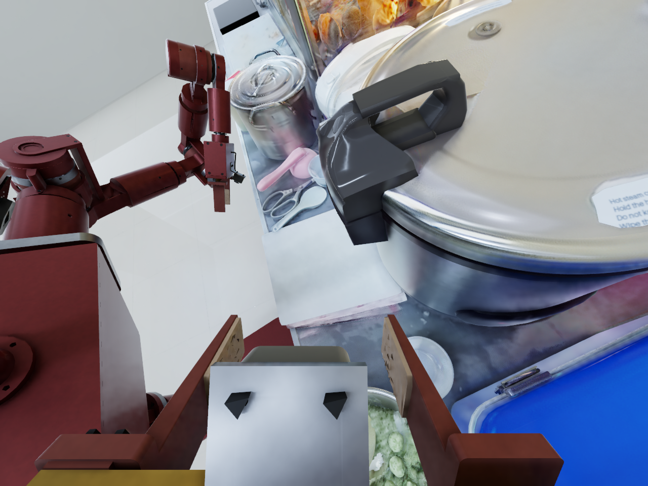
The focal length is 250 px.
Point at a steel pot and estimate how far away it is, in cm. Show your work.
Location: (291, 130)
Edge pixels: (252, 137), (315, 107)
Span in the image = √((315 - 252)² + (137 - 107)²) = 70 px
Actual span ≈ 20.6 cm
Distance = focal length × actual span / span in the image = 250 × 20.6 / 70 = 73.6 cm
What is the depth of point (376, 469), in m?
0.42
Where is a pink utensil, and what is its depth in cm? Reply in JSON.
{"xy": [295, 166], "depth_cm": 71.4}
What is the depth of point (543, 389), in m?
0.20
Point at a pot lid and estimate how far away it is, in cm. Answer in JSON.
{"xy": [265, 87], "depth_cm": 64.0}
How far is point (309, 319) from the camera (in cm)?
54.4
